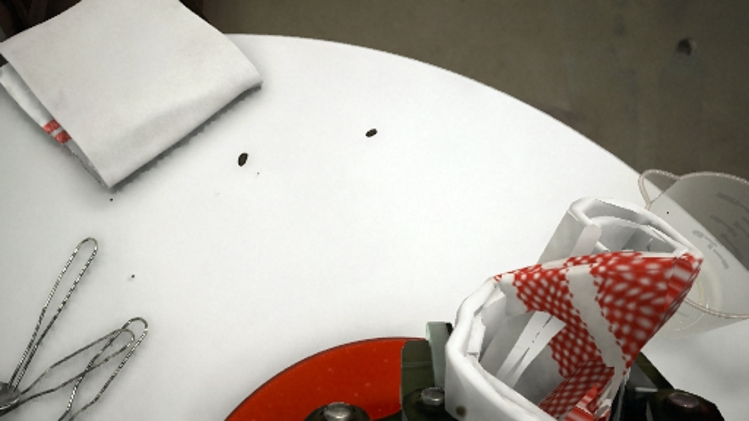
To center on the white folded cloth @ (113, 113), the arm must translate left.
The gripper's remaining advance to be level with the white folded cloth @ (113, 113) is 28.7 cm.
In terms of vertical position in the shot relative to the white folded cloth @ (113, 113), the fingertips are further down.
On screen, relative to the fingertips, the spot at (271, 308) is higher.
